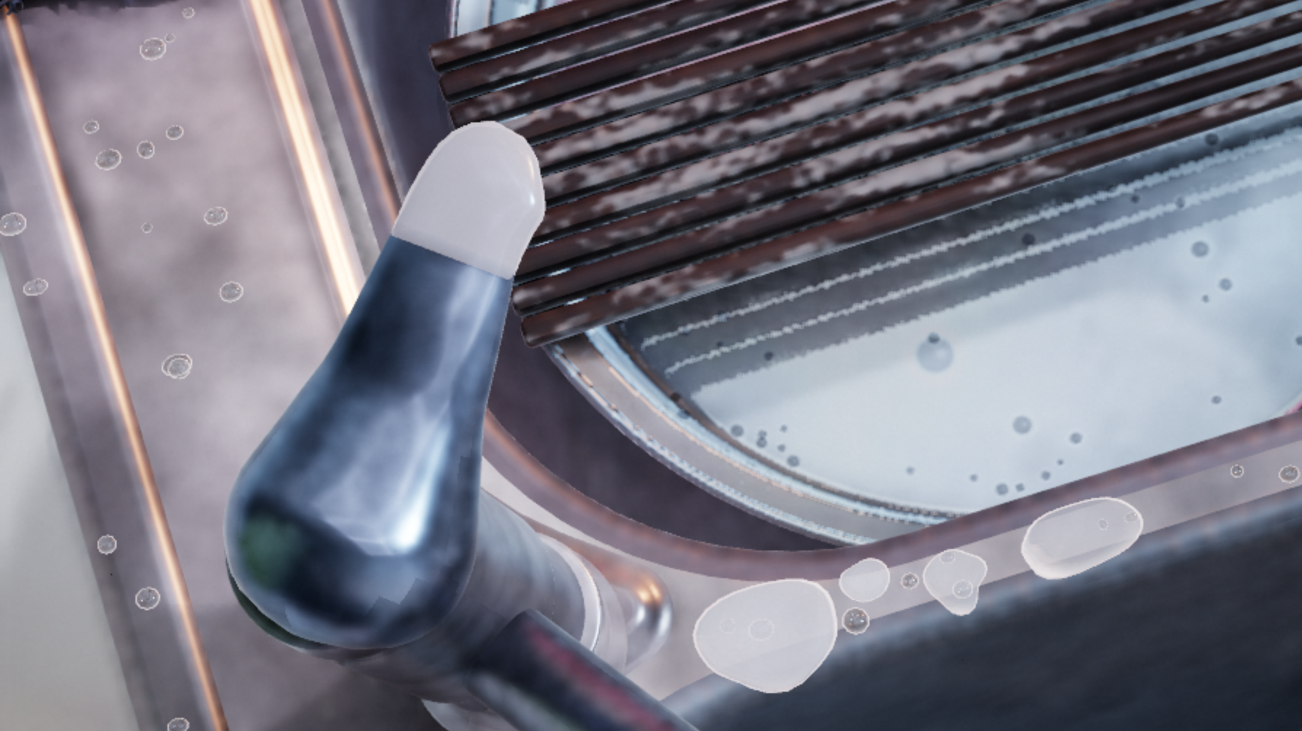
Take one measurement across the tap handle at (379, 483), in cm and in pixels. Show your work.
Physical span ≈ 10.4 cm
Edges: (284, 643), (544, 211)
Apparent span = √((544 - 284)² + (643 - 211)²) = 504 px
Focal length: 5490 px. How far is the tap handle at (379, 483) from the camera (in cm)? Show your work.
Depth = focal length × physical span / apparent span = 5490 × 10.4 / 504 = 113.3 cm
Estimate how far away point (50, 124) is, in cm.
126.8
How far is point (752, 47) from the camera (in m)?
1.361
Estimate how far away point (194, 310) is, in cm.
125.2
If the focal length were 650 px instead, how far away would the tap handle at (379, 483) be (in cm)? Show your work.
Depth = focal length × physical span / apparent span = 650 × 10.4 / 504 = 13.4 cm
